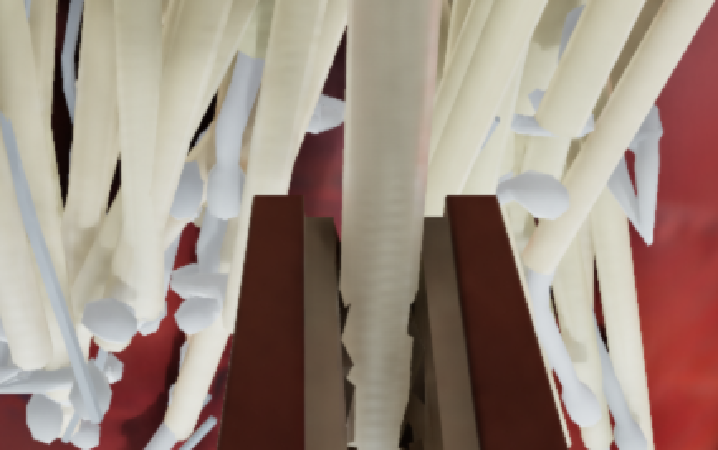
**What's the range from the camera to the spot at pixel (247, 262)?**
about 8.0 cm

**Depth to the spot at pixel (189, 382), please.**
about 18.9 cm

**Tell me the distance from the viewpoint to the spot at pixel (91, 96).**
about 13.8 cm

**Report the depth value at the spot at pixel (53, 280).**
about 13.9 cm

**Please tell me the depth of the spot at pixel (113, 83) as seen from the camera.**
about 13.7 cm

